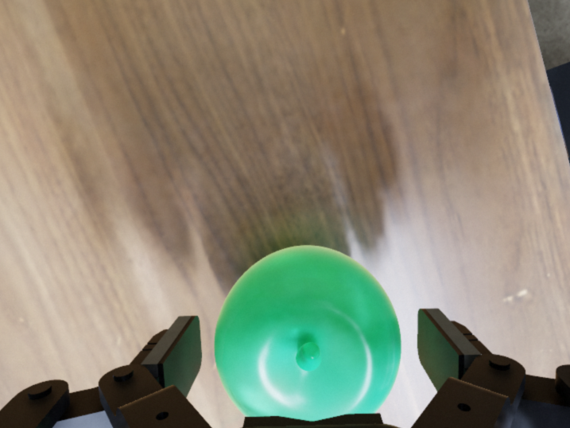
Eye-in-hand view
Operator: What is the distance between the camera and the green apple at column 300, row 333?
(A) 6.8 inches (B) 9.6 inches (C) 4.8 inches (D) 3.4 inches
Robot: (C)
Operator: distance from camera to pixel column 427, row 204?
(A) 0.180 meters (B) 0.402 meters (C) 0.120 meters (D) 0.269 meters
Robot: (A)
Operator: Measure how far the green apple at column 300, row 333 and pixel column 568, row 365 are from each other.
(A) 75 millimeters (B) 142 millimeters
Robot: (A)
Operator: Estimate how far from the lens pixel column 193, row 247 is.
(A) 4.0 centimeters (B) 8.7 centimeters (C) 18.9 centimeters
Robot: (C)
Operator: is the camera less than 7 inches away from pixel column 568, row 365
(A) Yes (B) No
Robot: (A)
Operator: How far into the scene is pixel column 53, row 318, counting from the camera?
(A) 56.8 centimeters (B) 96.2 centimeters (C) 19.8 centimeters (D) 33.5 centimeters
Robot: (C)
